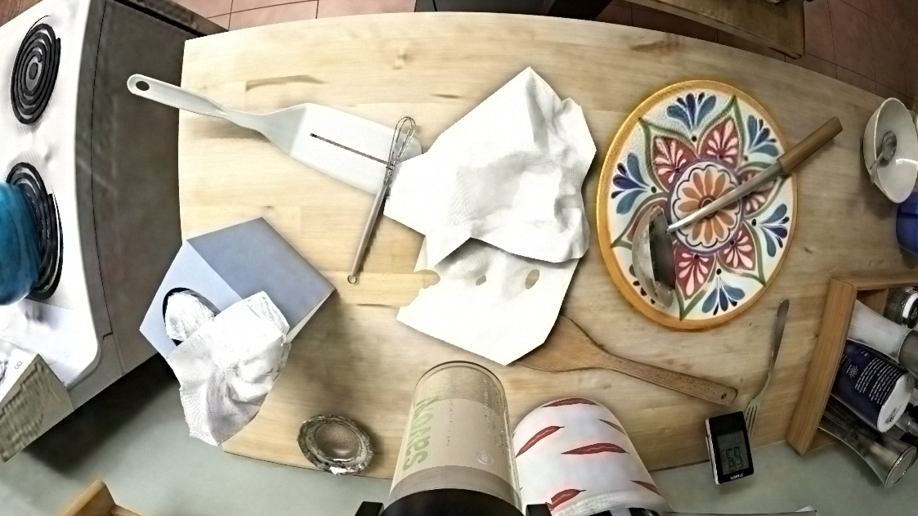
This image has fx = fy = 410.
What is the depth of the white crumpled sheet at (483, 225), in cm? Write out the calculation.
True size ≈ 27.0 cm
Endpoints: (433, 336), (547, 84)
Size in the image = √((547 − 433)² + (336 − 84)²) = 277 px
Depth = focal length × true size / size in the image = 410 × 27.0 / 277 = 40.0 cm
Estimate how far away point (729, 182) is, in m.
0.385
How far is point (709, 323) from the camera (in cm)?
39.9
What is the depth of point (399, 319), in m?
0.409
